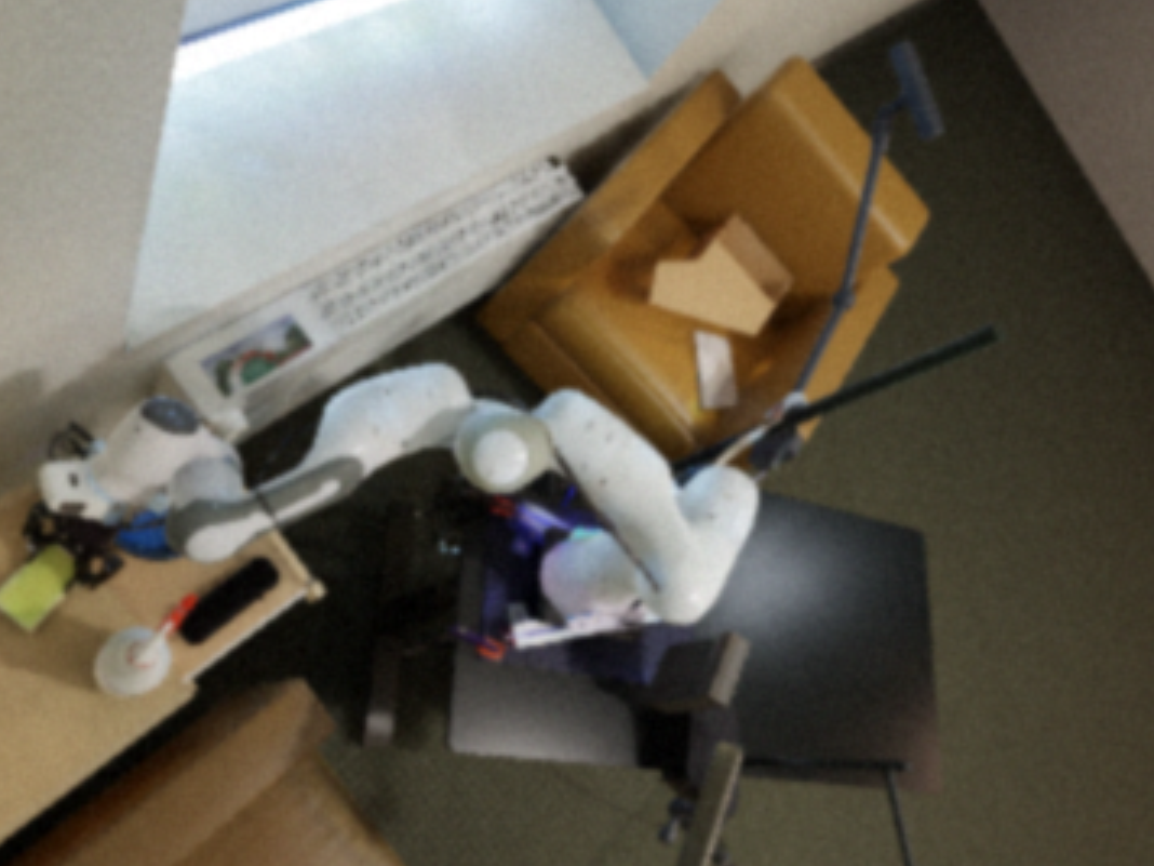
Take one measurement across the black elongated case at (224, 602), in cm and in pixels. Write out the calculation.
Physical size ≈ 18.1 cm
Endpoints: (181, 636), (275, 564)
Size in the image = √((275 − 181)² + (636 − 564)²) = 118 px
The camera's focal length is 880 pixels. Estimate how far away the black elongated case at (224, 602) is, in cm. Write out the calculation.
Depth = focal length × physical size / size in the image = 880 × 18.1 / 118 = 135.0 cm
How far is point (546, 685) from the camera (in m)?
1.576
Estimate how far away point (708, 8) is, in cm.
177.1
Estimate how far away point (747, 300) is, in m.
2.270
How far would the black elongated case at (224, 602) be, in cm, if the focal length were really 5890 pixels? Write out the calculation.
Depth = focal length × physical size / size in the image = 5890 × 18.1 / 118 = 903.5 cm
